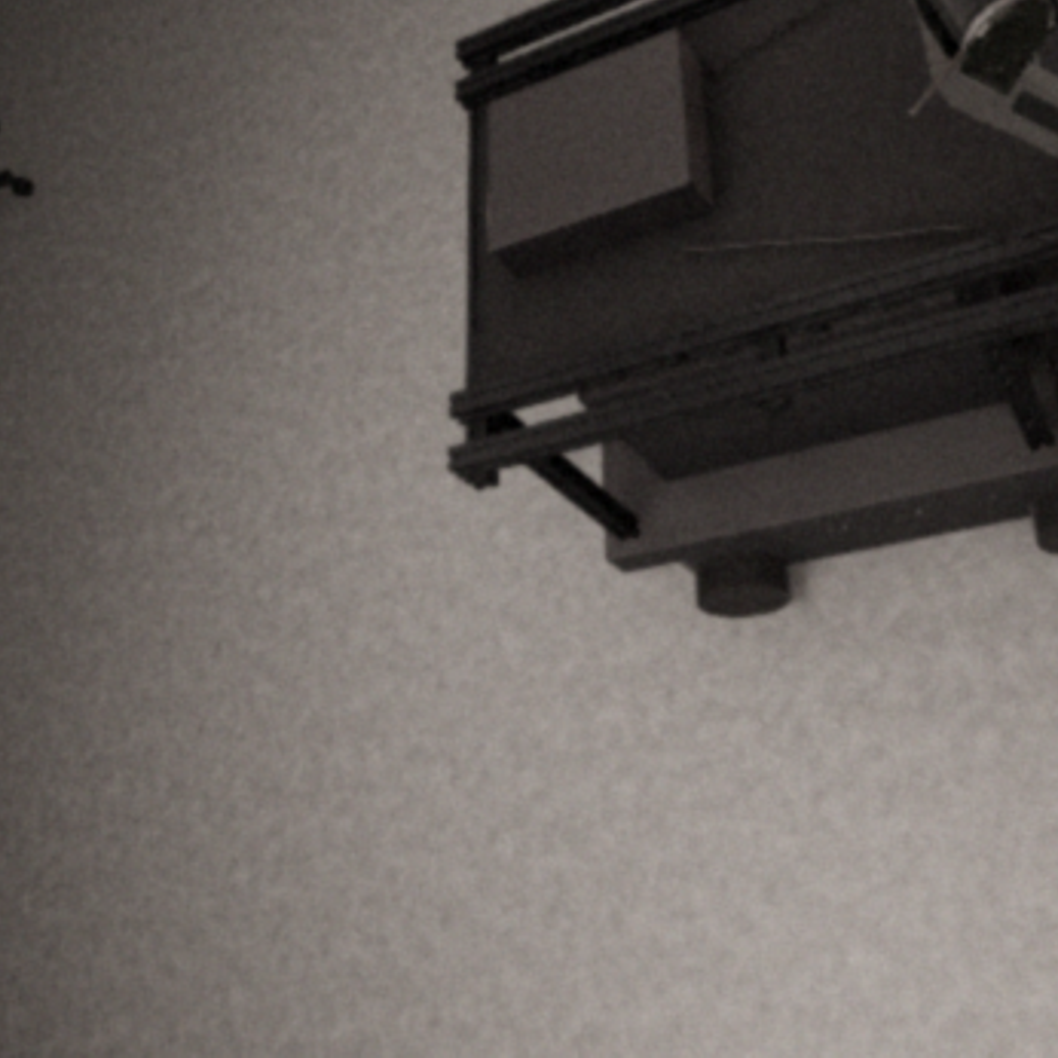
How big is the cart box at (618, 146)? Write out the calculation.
Real size ≈ 27.0 cm
Edges: (489, 189), (706, 117)
Size in the image = √((706 − 489)² + (189 − 117)²) = 229 px
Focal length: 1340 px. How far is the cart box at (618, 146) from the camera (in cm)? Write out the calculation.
Depth = focal length × real size / size in the image = 1340 × 27.0 / 229 = 158.0 cm
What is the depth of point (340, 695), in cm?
240.0
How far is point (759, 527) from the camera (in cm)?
183.5
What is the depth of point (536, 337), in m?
1.590
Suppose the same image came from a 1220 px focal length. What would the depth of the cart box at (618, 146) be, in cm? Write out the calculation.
Depth = focal length × real size / size in the image = 1220 × 27.0 / 229 = 143.8 cm
